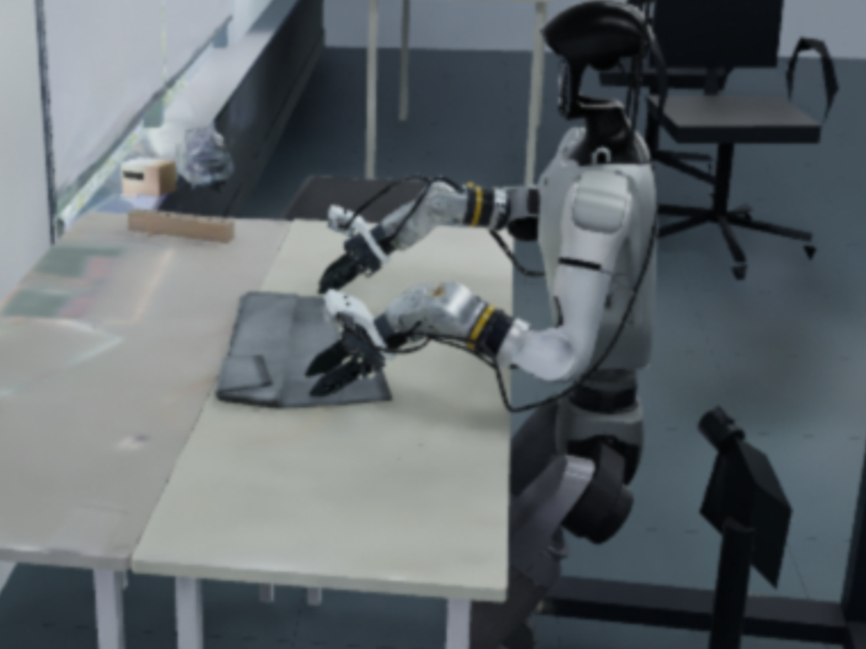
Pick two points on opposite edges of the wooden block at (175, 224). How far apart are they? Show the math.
Actual size: about 20.1 cm
Edges: (127, 219), (234, 232)
Size in the image = sqrt((234 - 127)^2 + (232 - 219)^2) = 108 px
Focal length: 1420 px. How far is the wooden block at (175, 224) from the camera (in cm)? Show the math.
Depth = focal length * actual size / size in the image = 1420 * 20.1 / 108 = 264.3 cm
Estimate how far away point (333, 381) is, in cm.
181.7
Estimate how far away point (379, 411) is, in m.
1.851
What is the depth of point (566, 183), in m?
1.803
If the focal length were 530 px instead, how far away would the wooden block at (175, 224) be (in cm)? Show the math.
Depth = focal length * actual size / size in the image = 530 * 20.1 / 108 = 98.6 cm
